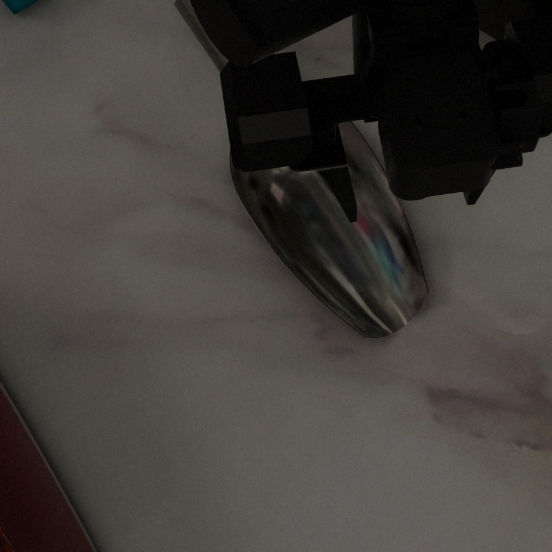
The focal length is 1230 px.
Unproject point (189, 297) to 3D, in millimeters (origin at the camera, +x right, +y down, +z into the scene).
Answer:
(-63, 15, 889)

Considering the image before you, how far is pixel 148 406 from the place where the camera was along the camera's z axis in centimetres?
87.9

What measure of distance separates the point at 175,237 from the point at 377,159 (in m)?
0.161

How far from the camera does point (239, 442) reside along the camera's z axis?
0.867 m

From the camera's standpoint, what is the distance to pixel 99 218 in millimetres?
906

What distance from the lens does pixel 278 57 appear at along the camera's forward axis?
0.606 metres

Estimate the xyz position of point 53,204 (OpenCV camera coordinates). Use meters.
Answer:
(-0.166, -0.053, 0.912)

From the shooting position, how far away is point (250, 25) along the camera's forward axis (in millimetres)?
489

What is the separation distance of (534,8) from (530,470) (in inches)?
34.52

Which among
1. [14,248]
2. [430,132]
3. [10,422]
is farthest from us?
[14,248]

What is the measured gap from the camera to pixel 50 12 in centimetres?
93.9

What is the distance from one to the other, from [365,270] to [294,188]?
0.080 meters

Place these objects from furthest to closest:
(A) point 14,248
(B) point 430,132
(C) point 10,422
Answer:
(A) point 14,248, (C) point 10,422, (B) point 430,132

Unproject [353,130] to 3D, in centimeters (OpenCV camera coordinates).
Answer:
(5.4, -10.2, 85.6)

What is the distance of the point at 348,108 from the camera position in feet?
1.958

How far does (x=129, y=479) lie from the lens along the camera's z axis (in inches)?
34.30

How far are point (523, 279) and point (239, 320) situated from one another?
20.4 centimetres

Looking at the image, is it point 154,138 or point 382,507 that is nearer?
point 382,507

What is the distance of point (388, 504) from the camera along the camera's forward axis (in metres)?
0.848

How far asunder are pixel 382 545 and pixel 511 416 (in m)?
0.126

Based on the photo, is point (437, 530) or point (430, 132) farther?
point (437, 530)

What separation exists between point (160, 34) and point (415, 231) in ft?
0.806
